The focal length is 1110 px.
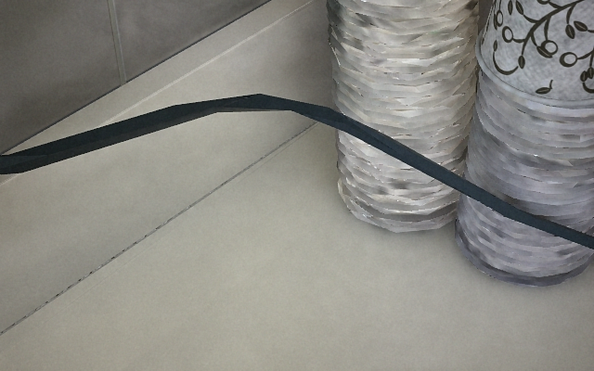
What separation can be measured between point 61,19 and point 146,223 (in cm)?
15.8

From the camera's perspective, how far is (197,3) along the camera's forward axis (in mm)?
671

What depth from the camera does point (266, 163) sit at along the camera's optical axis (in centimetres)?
76.0

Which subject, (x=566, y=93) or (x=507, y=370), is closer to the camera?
(x=566, y=93)

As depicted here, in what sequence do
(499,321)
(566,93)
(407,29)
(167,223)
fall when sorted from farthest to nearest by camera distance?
(167,223), (499,321), (407,29), (566,93)

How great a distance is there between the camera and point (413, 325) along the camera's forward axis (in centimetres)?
65.1

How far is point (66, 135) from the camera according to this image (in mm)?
625

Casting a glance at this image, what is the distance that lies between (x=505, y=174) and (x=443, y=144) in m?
0.060

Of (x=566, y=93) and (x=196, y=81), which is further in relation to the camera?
(x=196, y=81)

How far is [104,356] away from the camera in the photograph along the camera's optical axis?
25.13 inches

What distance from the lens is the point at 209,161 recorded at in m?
0.722

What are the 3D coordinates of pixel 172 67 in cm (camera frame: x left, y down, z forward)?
(7.5, -7.1, 67.2)

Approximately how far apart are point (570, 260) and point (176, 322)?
9.28 inches

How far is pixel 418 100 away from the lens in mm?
644

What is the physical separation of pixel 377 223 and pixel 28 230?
0.218 m

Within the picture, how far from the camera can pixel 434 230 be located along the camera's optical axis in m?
0.709

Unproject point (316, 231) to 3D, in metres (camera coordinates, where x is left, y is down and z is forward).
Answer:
(-0.012, 0.029, 0.710)

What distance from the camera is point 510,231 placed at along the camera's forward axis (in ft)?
2.123

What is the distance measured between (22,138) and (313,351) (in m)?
0.203

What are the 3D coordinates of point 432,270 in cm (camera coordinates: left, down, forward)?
(-8.3, 5.2, 68.3)

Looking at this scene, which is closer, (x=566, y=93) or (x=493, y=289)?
(x=566, y=93)

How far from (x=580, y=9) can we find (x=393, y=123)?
0.147 metres

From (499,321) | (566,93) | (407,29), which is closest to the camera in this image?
(566,93)
